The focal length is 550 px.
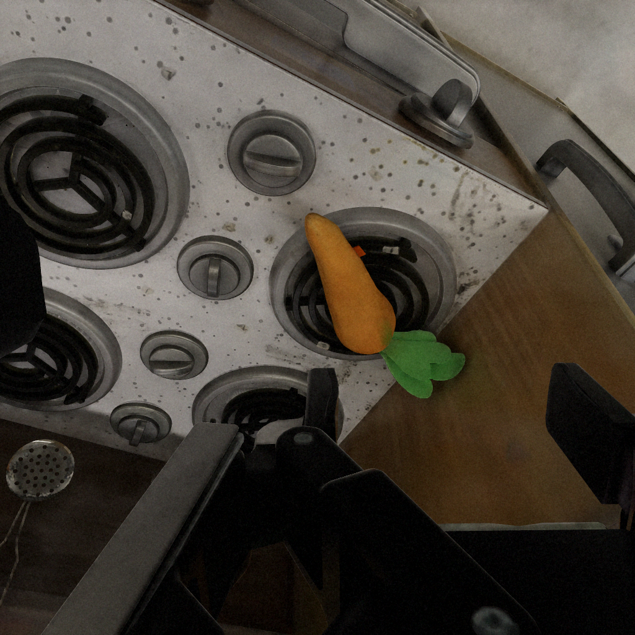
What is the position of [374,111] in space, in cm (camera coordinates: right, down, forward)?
(3.5, -12.7, 34.1)

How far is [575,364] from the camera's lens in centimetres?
15.5

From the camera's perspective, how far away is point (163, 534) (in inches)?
3.36

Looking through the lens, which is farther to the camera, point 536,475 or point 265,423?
point 265,423

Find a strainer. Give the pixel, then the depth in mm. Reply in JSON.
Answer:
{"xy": [15, 490], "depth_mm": 404}

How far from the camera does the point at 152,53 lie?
295 mm

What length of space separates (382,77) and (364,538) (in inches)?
15.50

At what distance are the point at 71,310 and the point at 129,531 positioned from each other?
350mm

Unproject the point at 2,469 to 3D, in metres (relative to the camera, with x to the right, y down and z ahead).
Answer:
(-0.265, 0.128, 0.463)

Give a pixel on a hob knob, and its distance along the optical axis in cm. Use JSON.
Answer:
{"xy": [260, 157], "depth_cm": 31.8}

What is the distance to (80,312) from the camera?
0.404m

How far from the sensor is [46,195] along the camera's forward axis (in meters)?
0.343

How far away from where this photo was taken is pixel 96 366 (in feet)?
1.424

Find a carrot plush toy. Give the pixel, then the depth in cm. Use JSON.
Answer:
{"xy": [368, 326], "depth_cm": 35.1}

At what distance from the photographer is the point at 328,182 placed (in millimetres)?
347

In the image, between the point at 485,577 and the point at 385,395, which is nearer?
the point at 485,577

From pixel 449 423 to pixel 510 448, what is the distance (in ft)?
0.211

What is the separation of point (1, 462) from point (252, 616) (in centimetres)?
25.1

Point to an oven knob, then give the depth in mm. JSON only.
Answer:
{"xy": [447, 111], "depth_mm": 356}

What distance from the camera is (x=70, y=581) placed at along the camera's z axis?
1.408 feet

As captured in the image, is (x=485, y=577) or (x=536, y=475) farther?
(x=536, y=475)
